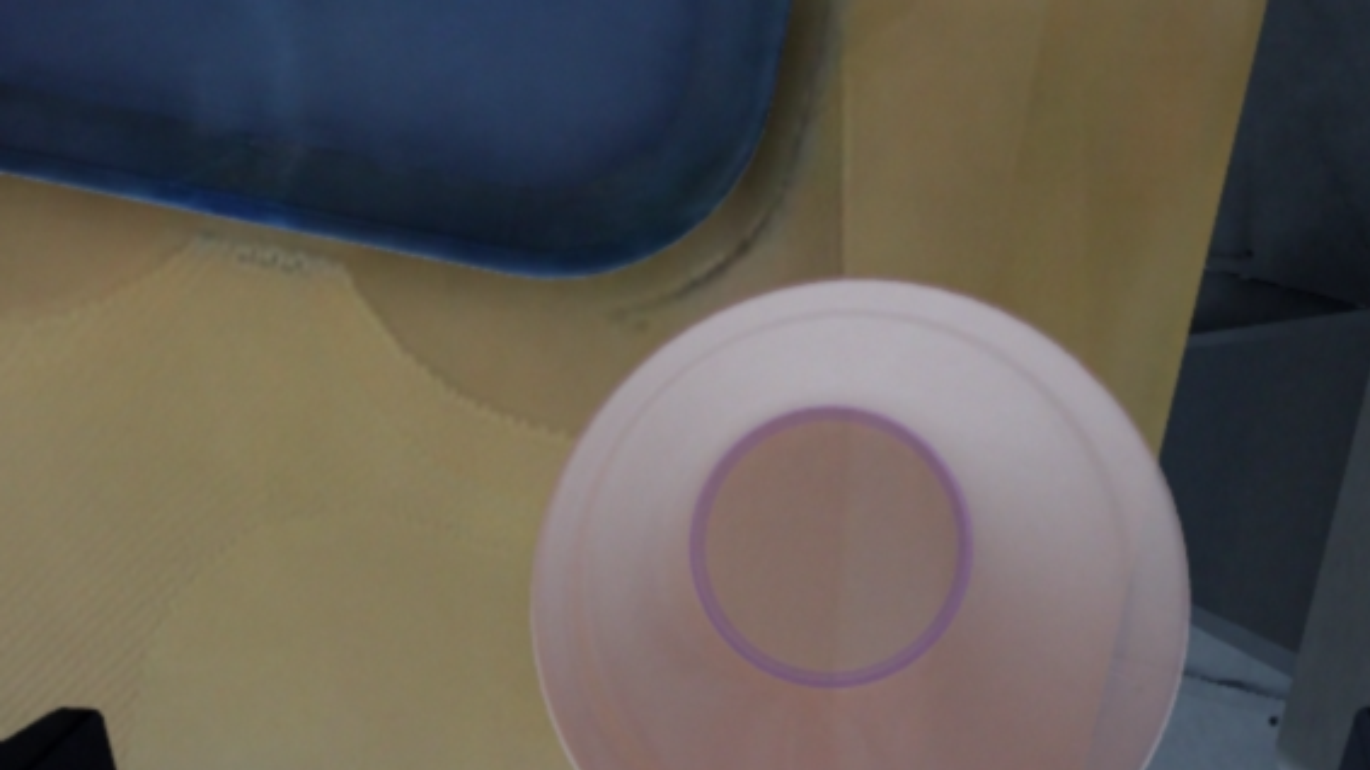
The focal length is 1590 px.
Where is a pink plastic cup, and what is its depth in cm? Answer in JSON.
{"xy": [988, 509], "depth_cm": 24.5}
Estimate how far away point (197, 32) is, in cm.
24.8
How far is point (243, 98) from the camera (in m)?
0.249
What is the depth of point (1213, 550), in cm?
59.0
